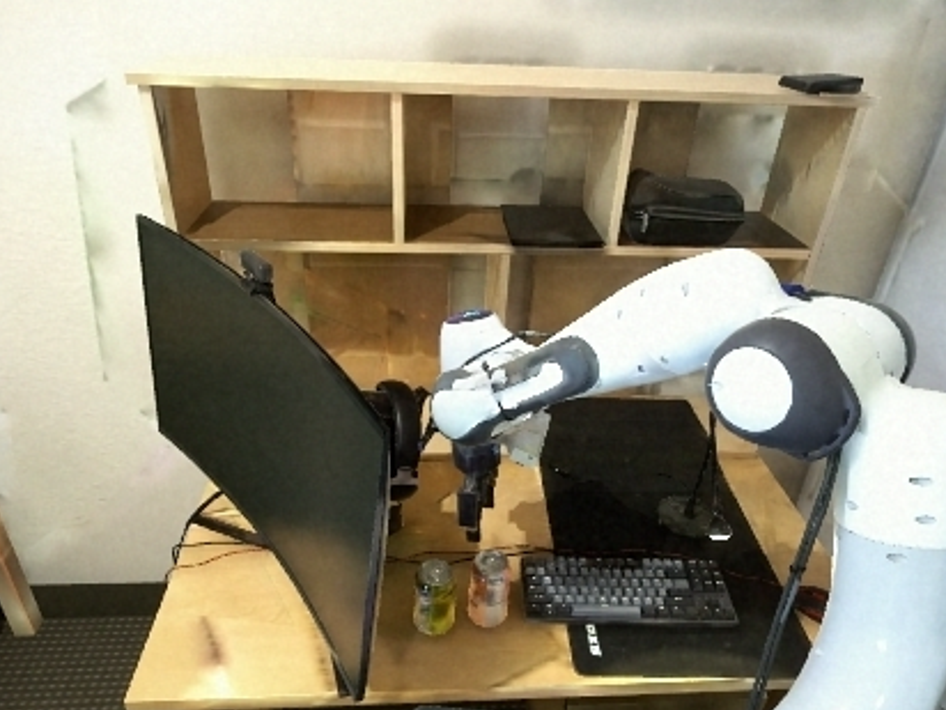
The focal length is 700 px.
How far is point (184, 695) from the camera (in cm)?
102.9
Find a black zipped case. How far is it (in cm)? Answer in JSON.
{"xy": [701, 210], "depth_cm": 125.6}
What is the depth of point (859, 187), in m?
1.561
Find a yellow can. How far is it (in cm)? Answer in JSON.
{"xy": [442, 607], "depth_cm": 110.4}
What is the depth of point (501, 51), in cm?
136.7
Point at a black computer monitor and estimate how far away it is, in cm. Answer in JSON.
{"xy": [274, 405], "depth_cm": 96.9}
